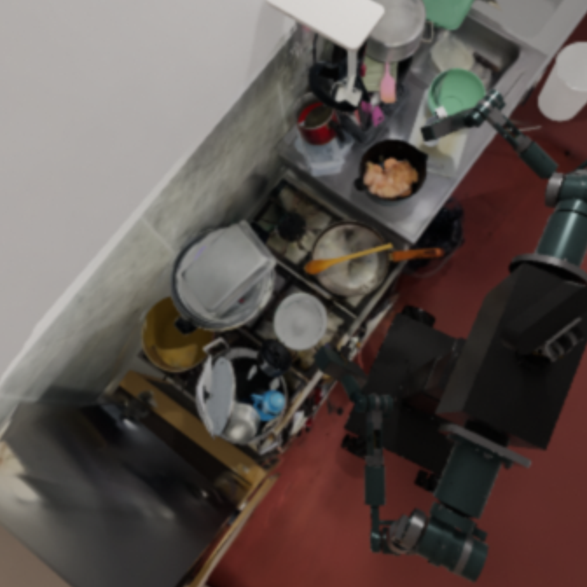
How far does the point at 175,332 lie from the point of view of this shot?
about 1.81 meters
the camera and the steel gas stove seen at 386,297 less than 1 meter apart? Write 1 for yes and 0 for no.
0
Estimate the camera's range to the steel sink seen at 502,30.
about 1.93 meters
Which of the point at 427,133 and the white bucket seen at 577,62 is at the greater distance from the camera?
the white bucket seen at 577,62
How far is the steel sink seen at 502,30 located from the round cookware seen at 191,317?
about 1.49 meters
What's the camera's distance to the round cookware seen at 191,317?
about 1.62 meters
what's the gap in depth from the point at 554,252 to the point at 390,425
about 1.12 meters
